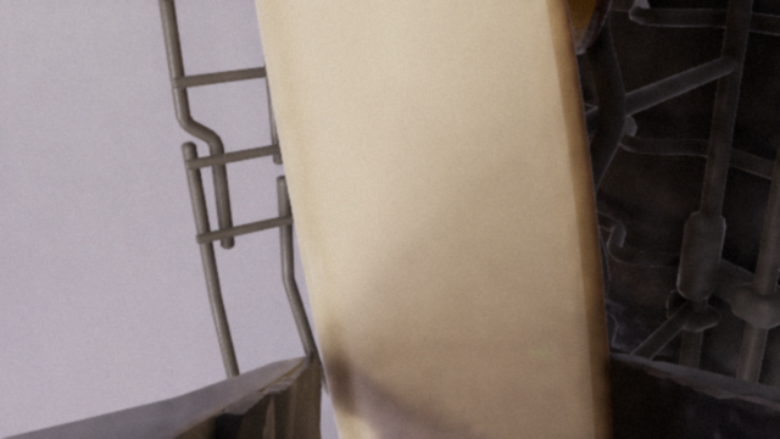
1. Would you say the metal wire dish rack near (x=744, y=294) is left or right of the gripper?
Right.
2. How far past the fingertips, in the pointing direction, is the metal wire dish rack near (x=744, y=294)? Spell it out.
Fifty-four millimetres.
